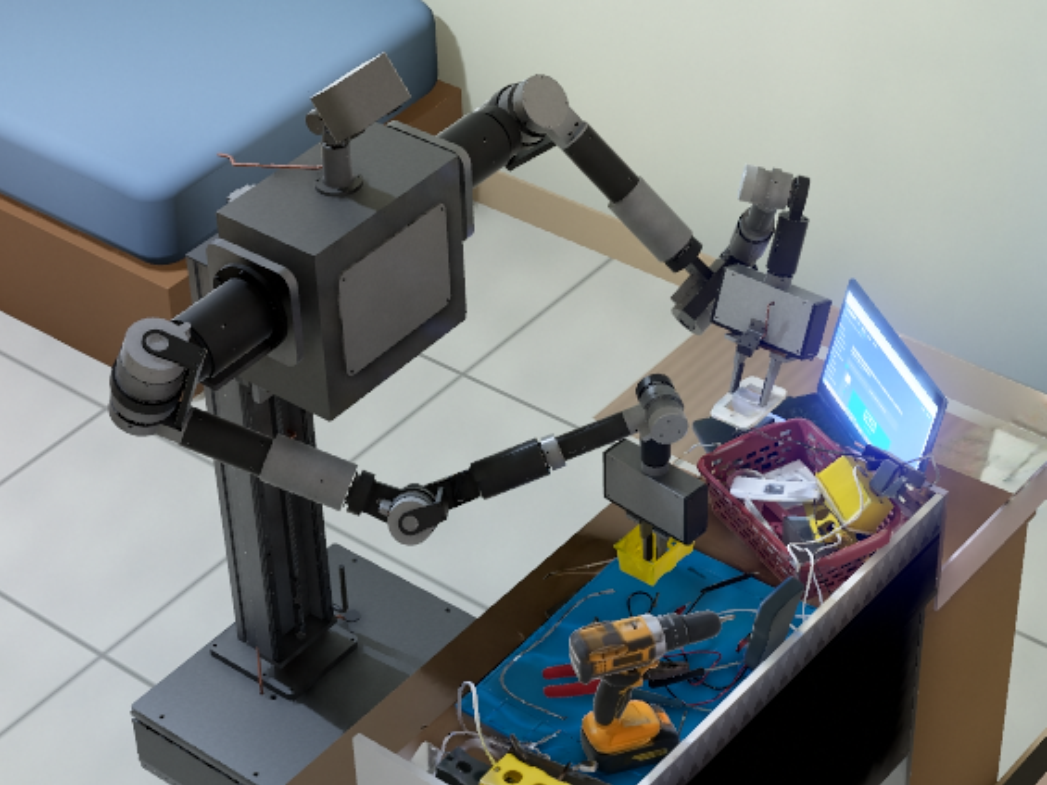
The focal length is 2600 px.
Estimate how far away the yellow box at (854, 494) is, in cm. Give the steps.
Real size ≈ 10.8 cm
Opposite edges: (833, 462), (876, 528)
Size in the image = √((876 - 833)² + (528 - 462)²) = 79 px
Depth = focal length × real size / size in the image = 2600 × 10.8 / 79 = 355.4 cm
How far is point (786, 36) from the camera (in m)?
5.062
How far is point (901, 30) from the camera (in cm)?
486.3
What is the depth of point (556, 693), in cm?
344.3
